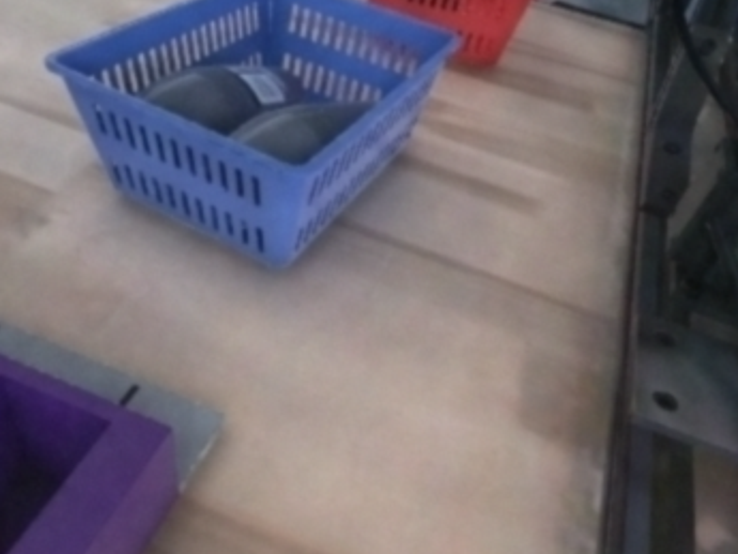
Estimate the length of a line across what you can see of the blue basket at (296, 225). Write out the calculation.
True size ≈ 12.7 cm
Edge pixels: (117, 27), (388, 162)
Apparent size = √((388 − 117)² + (162 − 27)²) = 303 px
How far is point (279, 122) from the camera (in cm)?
23.4
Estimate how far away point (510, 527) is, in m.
0.18
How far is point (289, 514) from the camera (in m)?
0.18
